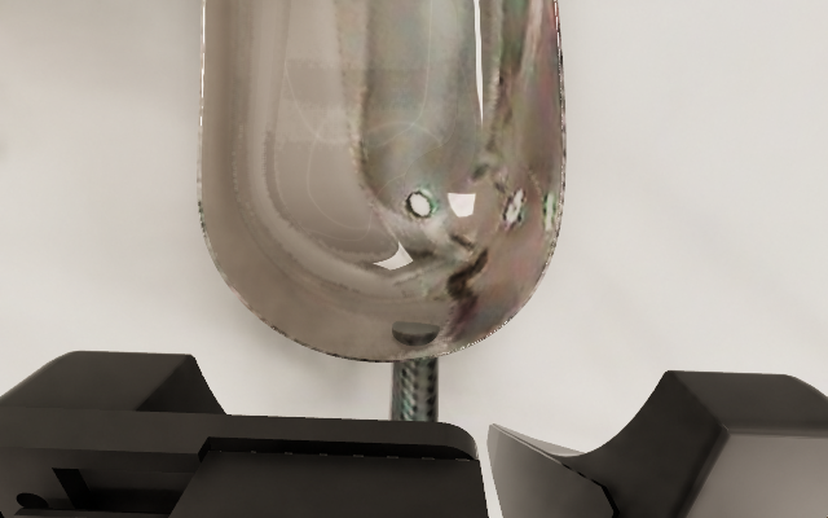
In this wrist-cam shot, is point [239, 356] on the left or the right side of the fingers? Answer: left
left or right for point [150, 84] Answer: left
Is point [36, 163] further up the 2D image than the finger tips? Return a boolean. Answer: true
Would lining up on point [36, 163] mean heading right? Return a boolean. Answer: false
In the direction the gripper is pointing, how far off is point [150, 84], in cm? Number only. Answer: 1.4
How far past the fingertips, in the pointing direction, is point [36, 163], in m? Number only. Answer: 0.007
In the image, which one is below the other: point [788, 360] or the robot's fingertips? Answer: the robot's fingertips
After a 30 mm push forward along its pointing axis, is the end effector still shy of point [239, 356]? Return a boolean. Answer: false
